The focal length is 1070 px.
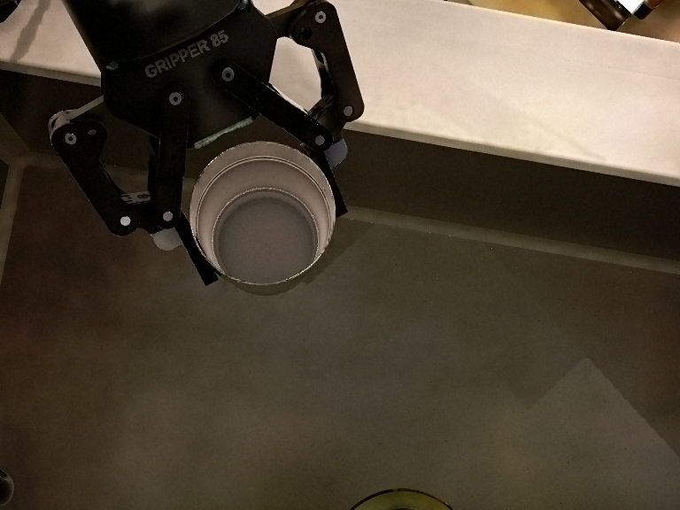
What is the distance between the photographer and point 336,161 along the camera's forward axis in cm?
52.1

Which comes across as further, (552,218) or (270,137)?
(552,218)

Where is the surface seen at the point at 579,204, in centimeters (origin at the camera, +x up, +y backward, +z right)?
(3.4, -73.7, 16.4)

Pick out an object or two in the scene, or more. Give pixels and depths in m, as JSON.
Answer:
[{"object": "silver cup", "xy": [286, 220], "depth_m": 0.582}]

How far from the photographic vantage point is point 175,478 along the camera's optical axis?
0.83m

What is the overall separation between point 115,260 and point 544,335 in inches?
13.58

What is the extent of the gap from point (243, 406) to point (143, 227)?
360 mm

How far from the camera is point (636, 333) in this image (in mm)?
864

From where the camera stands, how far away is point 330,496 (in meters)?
0.84

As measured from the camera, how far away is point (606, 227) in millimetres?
790

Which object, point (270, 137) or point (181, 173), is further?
point (270, 137)

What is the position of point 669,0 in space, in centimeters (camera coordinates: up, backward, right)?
(20.2, -85.2, 26.2)

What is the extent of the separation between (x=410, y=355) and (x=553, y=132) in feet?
0.90

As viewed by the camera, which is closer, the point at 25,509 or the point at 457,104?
the point at 457,104

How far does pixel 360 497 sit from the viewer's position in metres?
0.84

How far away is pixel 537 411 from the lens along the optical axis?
2.801 ft

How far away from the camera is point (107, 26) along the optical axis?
0.44m

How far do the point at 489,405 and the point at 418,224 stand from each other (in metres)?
0.15
